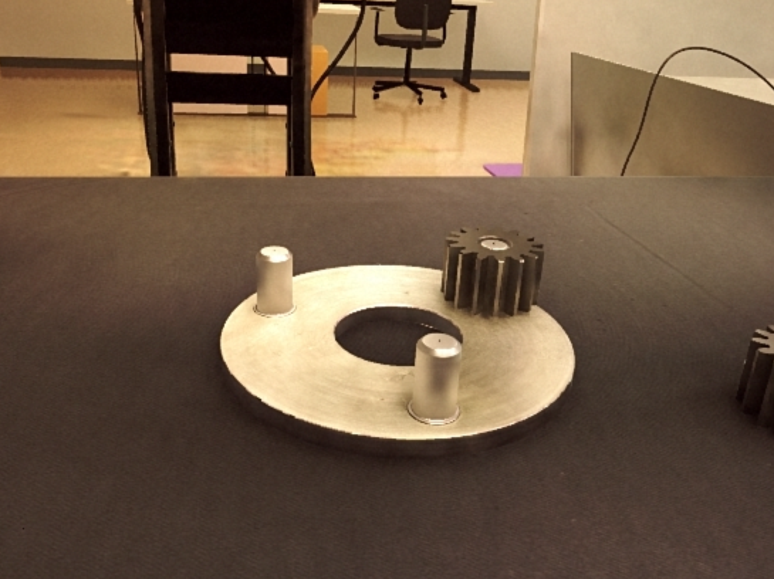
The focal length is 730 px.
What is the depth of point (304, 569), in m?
0.185
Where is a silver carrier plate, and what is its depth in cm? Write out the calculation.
Position in the image: (530, 365)
Edges: (220, 336), (570, 387)
Apparent span = sqrt((570 - 220)^2 + (387 - 336)^2) = 354 px
True span: about 13.1 cm
Depth = focal length * true span / apparent span = 730 * 13.1 / 354 = 27.0 cm
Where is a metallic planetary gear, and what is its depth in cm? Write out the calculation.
Position in the image: (509, 276)
Edges: (443, 267), (541, 276)
Apparent span = sqrt((541 - 443)^2 + (276 - 267)^2) = 98 px
True span: about 4.2 cm
Depth = focal length * true span / apparent span = 730 * 4.2 / 98 = 31.3 cm
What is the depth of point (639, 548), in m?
0.198
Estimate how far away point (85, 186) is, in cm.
46.8
